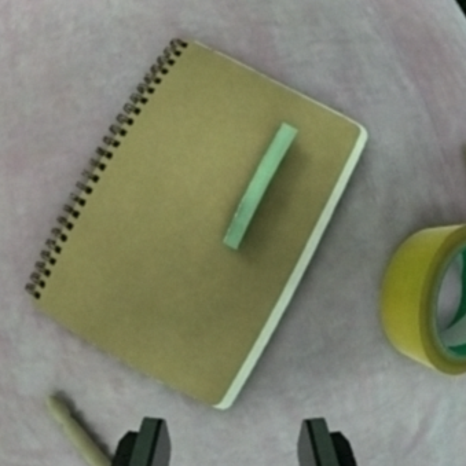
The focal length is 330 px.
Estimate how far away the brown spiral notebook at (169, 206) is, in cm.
20.6
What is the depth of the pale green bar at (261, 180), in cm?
18.7
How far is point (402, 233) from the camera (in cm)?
22.2
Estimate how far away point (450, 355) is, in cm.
16.9
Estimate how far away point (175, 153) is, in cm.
19.7
